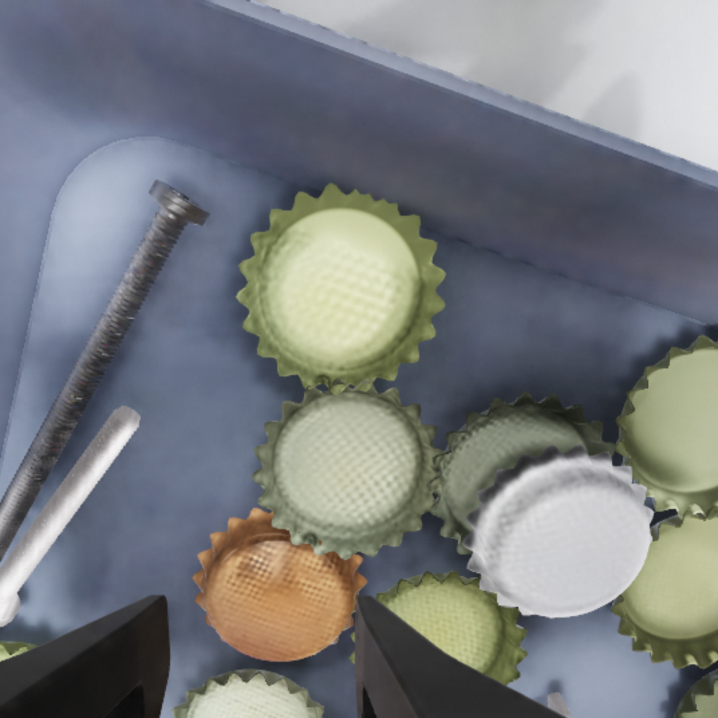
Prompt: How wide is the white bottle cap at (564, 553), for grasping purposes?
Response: It's about 1.1 inches across.

